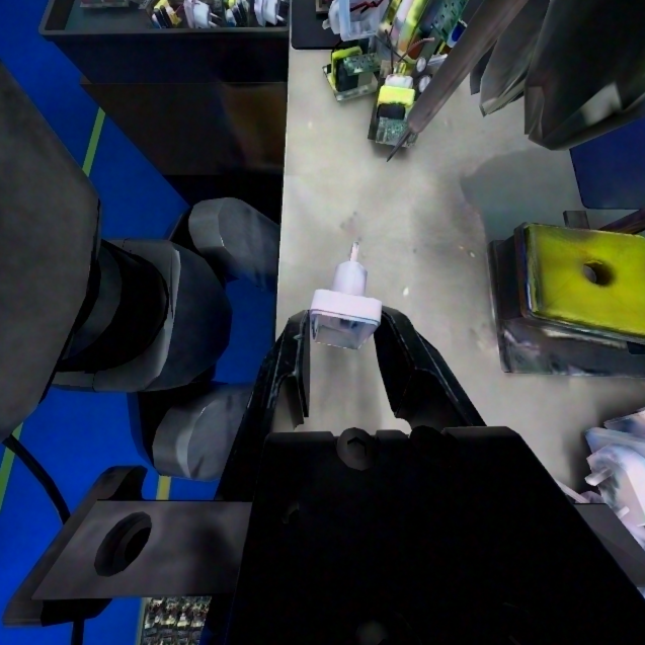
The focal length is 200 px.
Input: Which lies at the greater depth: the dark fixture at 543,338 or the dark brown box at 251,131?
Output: the dark brown box
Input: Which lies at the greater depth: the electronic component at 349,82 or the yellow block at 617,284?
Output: the electronic component
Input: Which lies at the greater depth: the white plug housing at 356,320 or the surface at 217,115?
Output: the surface at 217,115
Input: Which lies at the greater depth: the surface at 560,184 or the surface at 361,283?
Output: the surface at 560,184
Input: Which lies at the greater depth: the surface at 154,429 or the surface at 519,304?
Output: the surface at 154,429
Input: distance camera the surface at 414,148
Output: 179 mm
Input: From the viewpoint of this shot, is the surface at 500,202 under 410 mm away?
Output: yes
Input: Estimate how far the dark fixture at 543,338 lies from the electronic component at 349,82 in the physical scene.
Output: 273 mm
